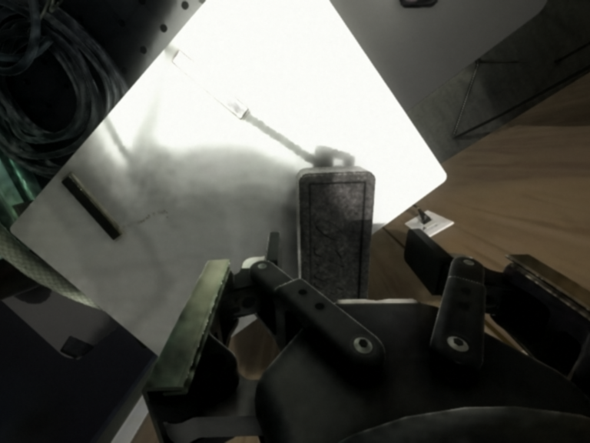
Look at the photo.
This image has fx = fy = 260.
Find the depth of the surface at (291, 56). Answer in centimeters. 17.4
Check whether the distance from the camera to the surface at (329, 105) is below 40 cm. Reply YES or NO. YES
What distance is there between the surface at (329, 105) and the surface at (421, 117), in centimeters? 111.6
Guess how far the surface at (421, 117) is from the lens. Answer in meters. 1.113
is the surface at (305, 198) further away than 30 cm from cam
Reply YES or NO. NO
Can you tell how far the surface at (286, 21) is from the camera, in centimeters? 16.8
